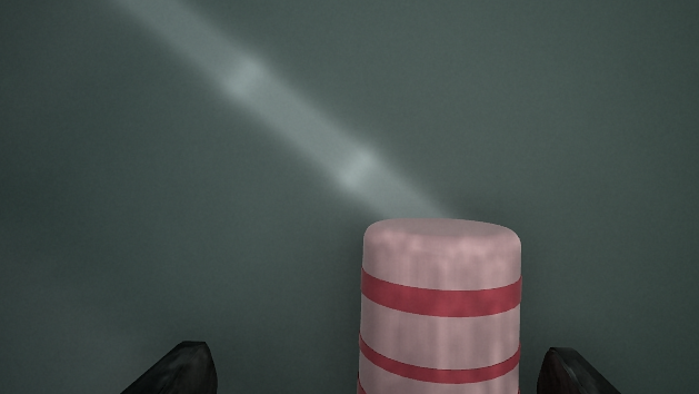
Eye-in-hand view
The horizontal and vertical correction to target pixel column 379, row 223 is 0.0 cm right and 3.2 cm up.
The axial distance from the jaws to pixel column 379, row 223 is 0.9 cm.
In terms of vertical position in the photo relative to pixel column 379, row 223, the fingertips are further down.
